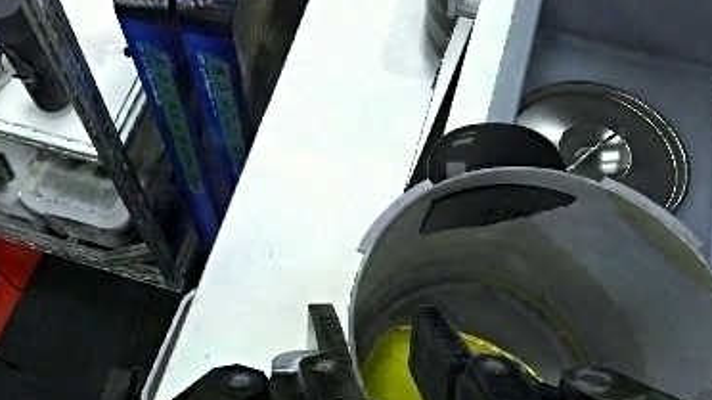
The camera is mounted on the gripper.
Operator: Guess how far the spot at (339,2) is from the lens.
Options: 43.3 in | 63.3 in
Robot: 43.3 in
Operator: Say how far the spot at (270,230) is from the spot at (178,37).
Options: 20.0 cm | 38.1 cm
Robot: 38.1 cm
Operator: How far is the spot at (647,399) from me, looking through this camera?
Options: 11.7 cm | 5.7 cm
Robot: 11.7 cm
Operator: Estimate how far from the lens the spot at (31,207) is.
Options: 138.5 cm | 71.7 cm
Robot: 138.5 cm
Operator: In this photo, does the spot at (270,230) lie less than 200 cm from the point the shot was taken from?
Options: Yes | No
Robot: Yes
